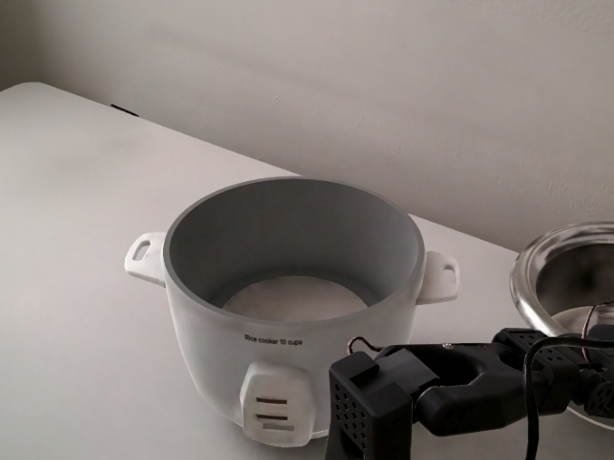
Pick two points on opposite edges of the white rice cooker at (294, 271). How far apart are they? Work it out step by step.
True size ≈ 23.3 cm
Endpoints: (192, 379), (371, 190)
Size in the image = √((371 − 192)² + (379 − 190)²) = 260 px
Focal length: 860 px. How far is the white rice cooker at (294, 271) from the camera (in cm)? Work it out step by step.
Depth = focal length × true size / size in the image = 860 × 23.3 / 260 = 77.1 cm
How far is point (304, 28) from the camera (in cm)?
107.9
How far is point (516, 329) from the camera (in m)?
0.551
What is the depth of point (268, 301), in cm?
78.7
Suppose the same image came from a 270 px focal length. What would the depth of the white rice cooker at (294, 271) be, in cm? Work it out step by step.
Depth = focal length × true size / size in the image = 270 × 23.3 / 260 = 24.2 cm
